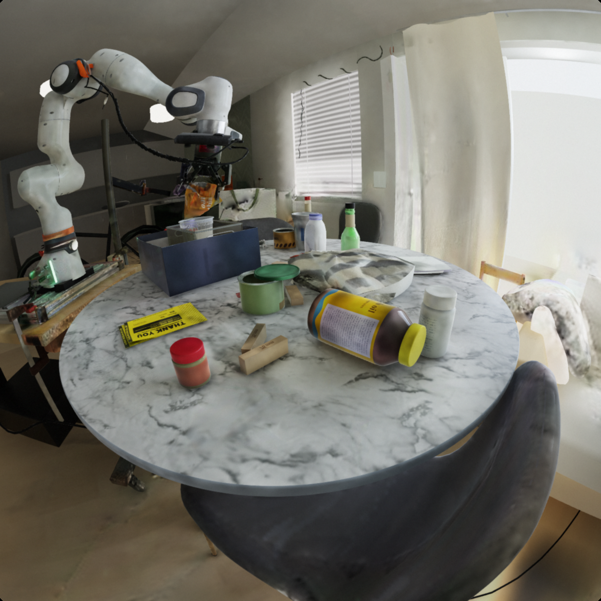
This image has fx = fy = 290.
<question>How far does the orange packet at x=202, y=194 lie from the point of view of this shot?</question>
<answer>Depth: 725 mm.</answer>
<question>how far away is pixel x=295, y=464 from the camera in this shot</question>
<answer>I'd say 242 mm.</answer>
<question>Work out how far the dark blue box at x=208, y=256 is from the camera's viewpoint.</question>
<answer>Roughly 679 mm.</answer>
<question>How far is it from the orange packet at x=202, y=194 over to the dark blue box at x=208, y=256?</question>
<answer>It comes to 192 mm.</answer>
